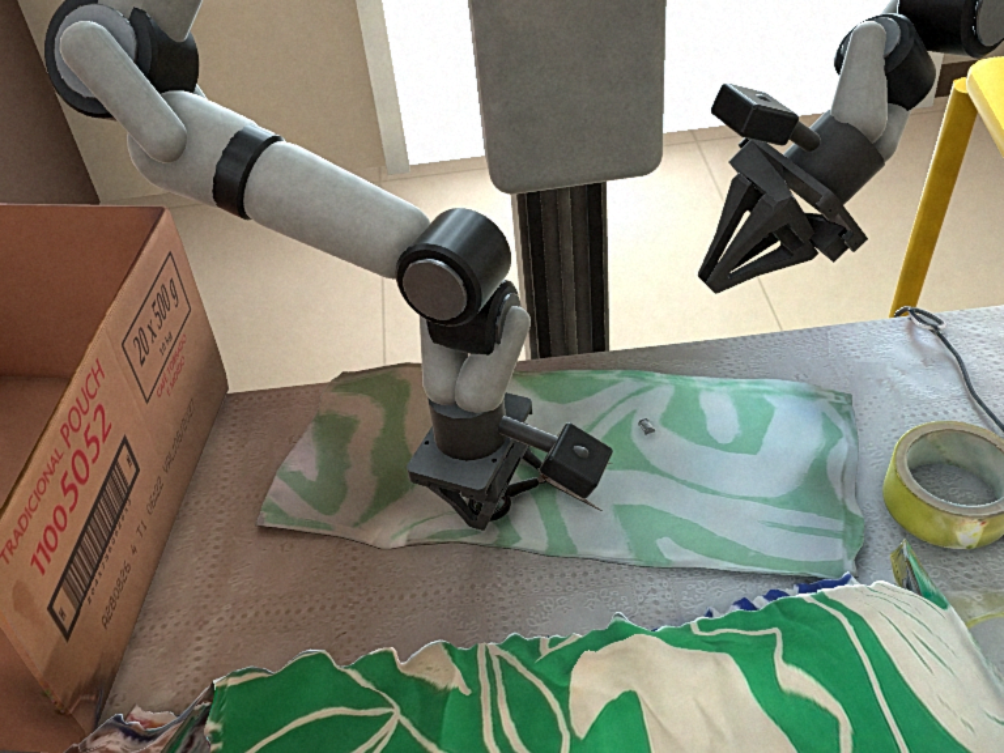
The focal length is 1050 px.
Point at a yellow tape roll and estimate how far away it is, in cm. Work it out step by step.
Pixel: (975, 450)
Edge pixels: (943, 420), (943, 546)
Apparent span = 546 - 420 = 126 px
Actual span ≈ 10.8 cm
Distance from the camera = focal length · actual span / apparent span = 1050 · 10.8 / 126 = 90.0 cm
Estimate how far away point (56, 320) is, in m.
1.012
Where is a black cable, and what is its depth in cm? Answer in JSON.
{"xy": [952, 348], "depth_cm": 99.1}
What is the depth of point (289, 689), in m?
0.648
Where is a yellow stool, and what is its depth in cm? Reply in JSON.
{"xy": [986, 80], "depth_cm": 126.7}
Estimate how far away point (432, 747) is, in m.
0.611
